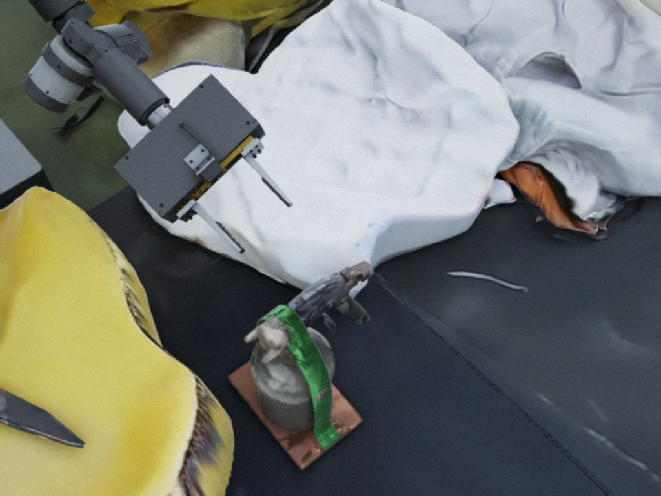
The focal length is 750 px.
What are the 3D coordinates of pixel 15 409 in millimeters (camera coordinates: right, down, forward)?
(-360, 184, 854)

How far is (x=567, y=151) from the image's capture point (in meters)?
1.102

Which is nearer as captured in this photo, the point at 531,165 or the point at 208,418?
the point at 208,418

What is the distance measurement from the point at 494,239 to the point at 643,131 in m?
0.258

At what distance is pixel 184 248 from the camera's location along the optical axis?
44.13 inches

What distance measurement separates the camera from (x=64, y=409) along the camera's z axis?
34.66 inches

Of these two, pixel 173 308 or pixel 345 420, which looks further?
pixel 173 308

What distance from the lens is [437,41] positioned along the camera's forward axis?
42.38 inches

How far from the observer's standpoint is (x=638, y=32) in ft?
3.361

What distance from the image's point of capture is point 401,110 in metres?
1.126

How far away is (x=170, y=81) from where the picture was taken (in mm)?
1298

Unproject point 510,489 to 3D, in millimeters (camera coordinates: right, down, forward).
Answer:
(226, 304, 940)

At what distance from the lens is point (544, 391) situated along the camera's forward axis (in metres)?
1.008

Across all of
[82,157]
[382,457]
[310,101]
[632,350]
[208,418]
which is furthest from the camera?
[82,157]

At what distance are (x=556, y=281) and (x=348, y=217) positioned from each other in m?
0.329

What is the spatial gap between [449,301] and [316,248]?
0.747ft

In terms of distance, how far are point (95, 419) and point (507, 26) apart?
0.782 meters
